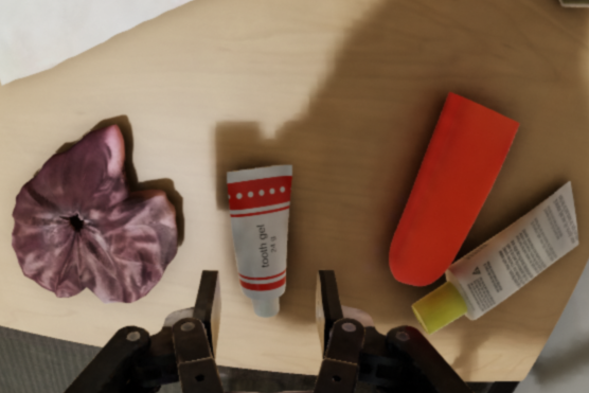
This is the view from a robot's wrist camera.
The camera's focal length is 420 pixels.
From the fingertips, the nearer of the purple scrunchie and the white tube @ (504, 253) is the purple scrunchie.
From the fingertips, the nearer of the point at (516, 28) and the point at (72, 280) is the point at (72, 280).
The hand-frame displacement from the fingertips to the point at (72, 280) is 11.6 cm left, 1.9 cm down and 3.0 cm forward.
